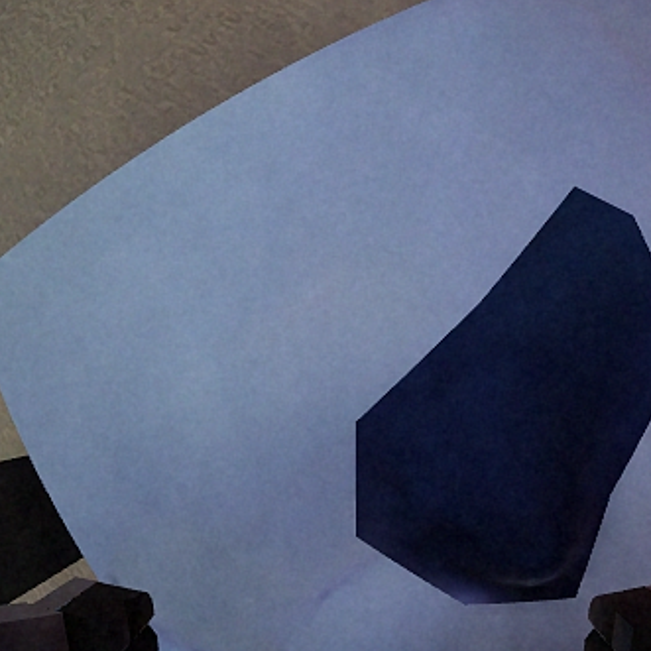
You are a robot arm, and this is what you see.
(1) How far off is the dark blue irregular sheet at 553,355 from whoever took this picture? Tell me briefly.
Solution: Its depth is about 227mm.
(2) How far does the camera sit from the point at 8,522? Tell me briefly.
Solution: It's about 469mm away.
(3) How much distance separates the camera from the point at 414,380? Tell me briefly.
Solution: It's about 238mm away.
(4) is the point at 602,384 closer than 470mm to the camera
Yes or no?
Solution: yes
(5) Is the point at 600,419 more distant from the camera than 95mm? Yes or no?
Solution: yes
(6) how far apart the point at 414,380 and the dark blue irregular sheet at 553,355
Tell me briefly.
Solution: Around 67mm, point to point.
(7) Estimate the real-world distance between the point at 408,439 and the point at 616,329. Tell me briefly.
Solution: About 117mm.
